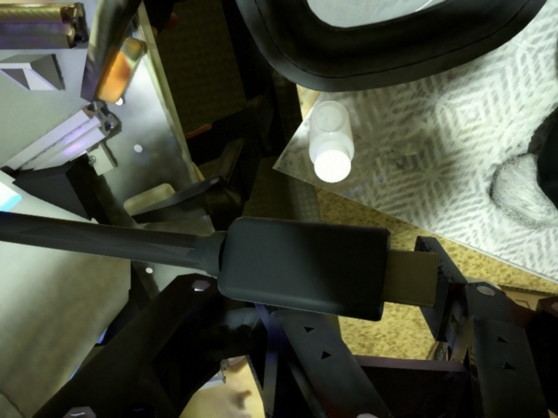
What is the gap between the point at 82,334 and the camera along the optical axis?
32.3cm

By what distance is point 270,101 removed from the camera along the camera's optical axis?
45.11 inches

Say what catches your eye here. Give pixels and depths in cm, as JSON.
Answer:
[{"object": "translucent white bottle", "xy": [331, 120], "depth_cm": 33.3}]

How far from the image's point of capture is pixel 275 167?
1.359ft

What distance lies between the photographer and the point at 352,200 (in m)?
0.429

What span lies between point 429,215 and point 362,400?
380mm

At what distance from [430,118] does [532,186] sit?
100 mm

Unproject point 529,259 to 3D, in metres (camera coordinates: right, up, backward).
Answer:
(0.260, -0.052, -0.452)

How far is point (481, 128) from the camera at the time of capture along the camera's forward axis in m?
0.379

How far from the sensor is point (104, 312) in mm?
355

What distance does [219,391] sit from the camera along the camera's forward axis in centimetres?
55.1

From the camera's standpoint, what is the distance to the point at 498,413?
0.077 m

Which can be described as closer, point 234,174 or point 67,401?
point 67,401

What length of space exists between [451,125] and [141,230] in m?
0.354

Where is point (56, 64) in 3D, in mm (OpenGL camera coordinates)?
(-168, 109, -333)

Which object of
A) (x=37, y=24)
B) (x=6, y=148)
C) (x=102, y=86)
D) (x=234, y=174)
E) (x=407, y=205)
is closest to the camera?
(x=37, y=24)

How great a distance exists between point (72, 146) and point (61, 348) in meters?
0.147

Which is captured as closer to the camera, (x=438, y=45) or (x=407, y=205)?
(x=438, y=45)
